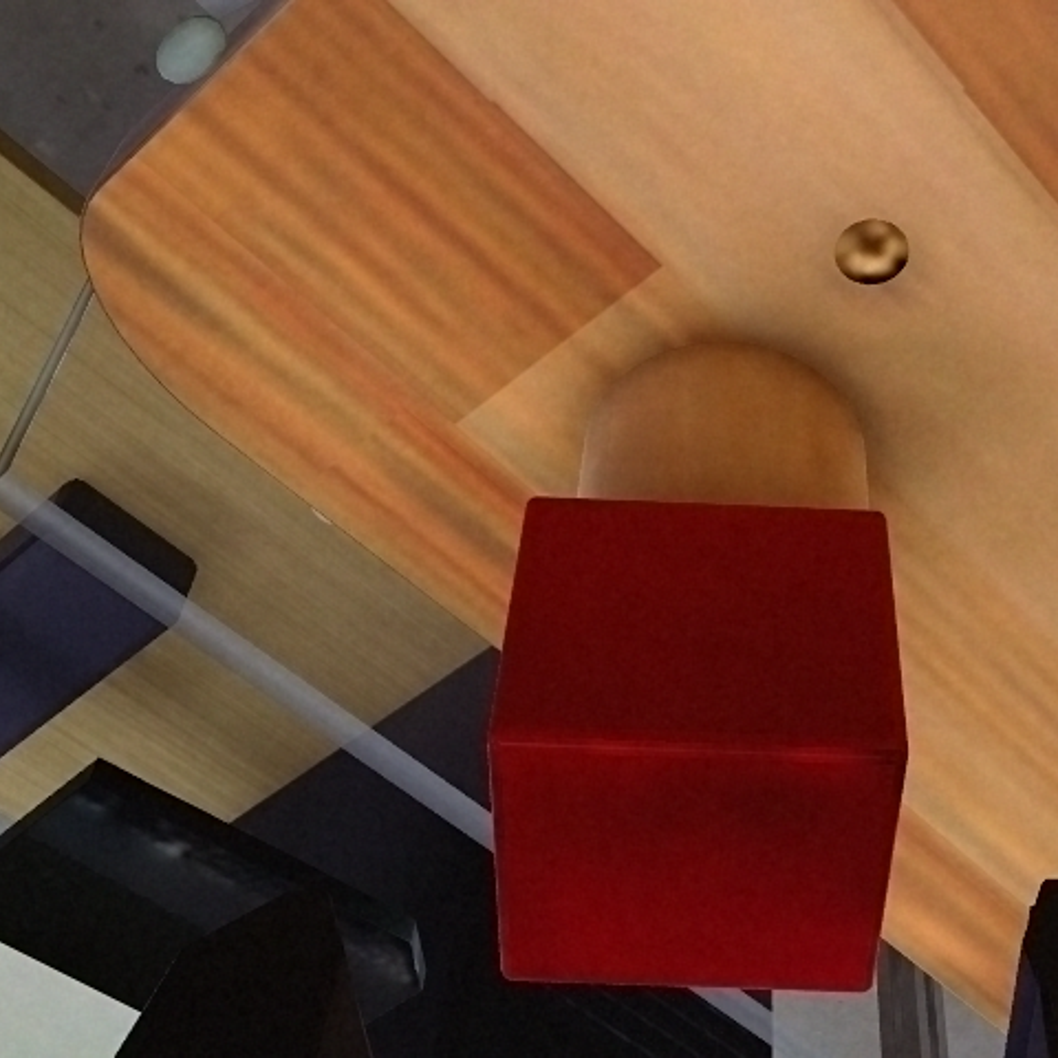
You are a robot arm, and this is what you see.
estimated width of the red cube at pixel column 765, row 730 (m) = 0.030
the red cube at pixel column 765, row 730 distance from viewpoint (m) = 0.125
